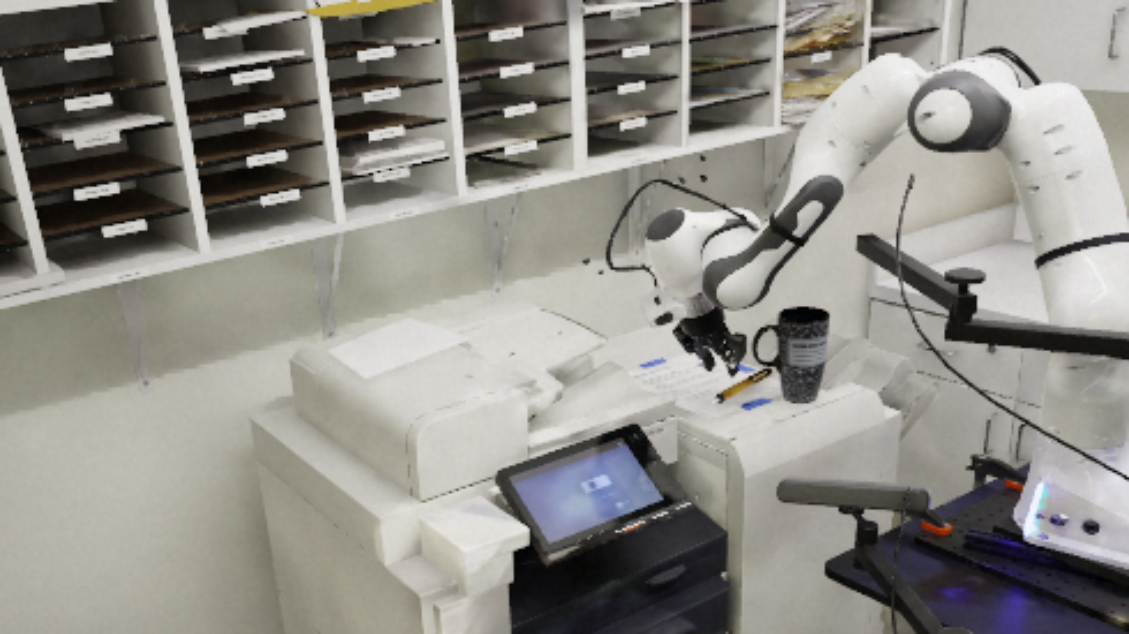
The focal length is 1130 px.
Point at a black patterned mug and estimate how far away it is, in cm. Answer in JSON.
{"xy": [809, 333], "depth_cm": 195.3}
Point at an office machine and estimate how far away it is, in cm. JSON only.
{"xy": [441, 448], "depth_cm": 175.8}
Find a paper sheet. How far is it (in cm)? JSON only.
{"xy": [420, 344], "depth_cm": 205.5}
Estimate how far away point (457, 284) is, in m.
2.423
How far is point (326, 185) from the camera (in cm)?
187.5
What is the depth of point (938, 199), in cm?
310.0
